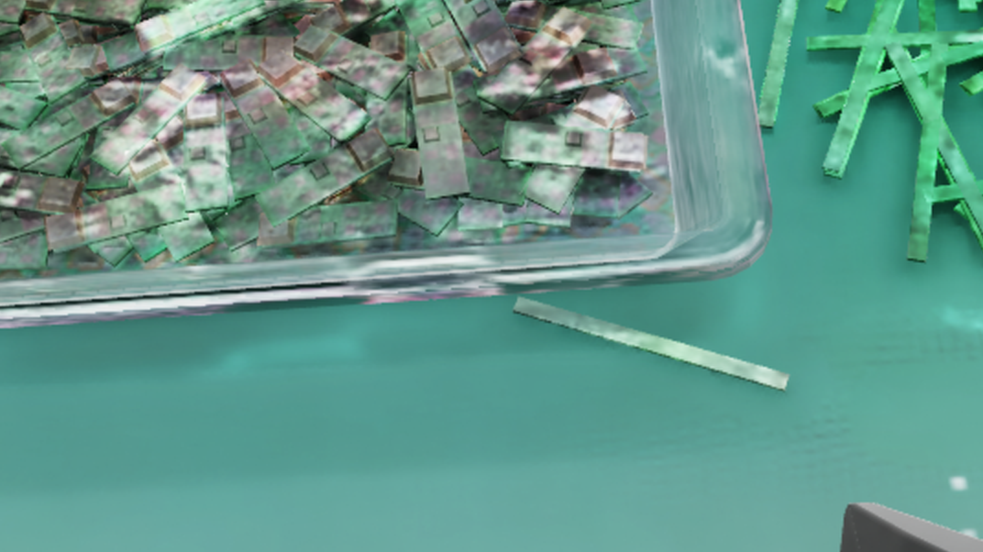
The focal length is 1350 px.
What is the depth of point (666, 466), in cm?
28.1
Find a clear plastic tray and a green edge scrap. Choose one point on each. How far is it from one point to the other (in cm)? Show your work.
Clear plastic tray: pixel (706, 0), depth: about 30.9 cm
Green edge scrap: pixel (765, 378), depth: about 28.7 cm
Difference across the image: about 8.5 cm
Depth difference = 30.9 - 28.7 = 2.2 cm
Straight-line distance = sqrt(difference across the image^2 + depth difference^2) = sqrt(8.5^2 + 2.2^2) = 8.8 cm
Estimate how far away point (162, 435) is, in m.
0.30
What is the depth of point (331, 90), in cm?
32.6
